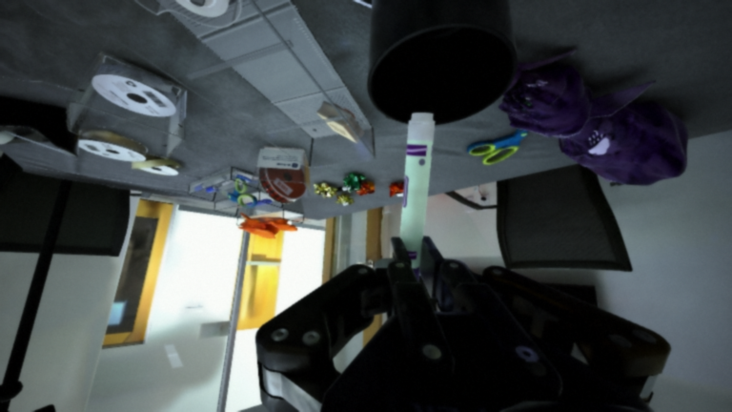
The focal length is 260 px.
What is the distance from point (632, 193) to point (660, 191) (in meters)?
0.093

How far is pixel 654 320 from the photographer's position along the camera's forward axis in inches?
46.53

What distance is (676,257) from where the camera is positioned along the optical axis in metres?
1.167

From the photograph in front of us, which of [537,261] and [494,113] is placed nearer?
[494,113]

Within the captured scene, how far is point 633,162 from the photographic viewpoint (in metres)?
0.347

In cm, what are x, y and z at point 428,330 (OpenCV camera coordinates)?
(1.9, 3.7, 7.6)

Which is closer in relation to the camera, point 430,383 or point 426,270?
point 430,383

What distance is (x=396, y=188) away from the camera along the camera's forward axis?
2.193 feet

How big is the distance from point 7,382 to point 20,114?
26.70 inches

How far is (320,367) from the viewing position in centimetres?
7.6

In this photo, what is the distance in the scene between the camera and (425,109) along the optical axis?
0.628ft

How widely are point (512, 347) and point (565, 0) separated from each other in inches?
11.37

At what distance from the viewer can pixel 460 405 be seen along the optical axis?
61 mm

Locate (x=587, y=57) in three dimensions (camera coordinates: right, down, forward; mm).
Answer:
(236, -158, 273)

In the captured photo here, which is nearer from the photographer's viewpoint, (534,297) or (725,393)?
(534,297)

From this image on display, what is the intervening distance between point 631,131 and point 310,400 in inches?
18.25

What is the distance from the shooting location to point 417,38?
20.1 centimetres
